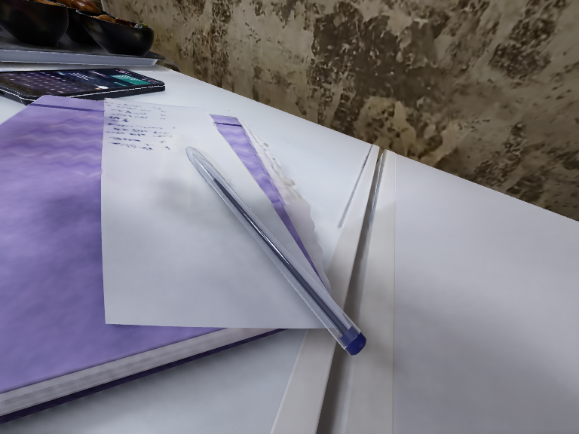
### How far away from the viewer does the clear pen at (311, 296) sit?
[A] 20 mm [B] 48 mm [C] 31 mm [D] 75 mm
[D] 75 mm

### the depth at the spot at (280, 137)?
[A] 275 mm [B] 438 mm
[A] 275 mm

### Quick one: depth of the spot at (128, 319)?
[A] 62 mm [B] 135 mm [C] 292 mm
[A] 62 mm

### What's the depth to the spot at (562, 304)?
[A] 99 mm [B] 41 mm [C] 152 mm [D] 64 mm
[C] 152 mm

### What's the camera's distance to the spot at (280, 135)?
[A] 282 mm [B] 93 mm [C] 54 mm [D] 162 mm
[A] 282 mm

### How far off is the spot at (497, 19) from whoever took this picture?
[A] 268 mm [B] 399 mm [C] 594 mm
[A] 268 mm

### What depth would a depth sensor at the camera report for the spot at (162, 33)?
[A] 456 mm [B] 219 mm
[A] 456 mm

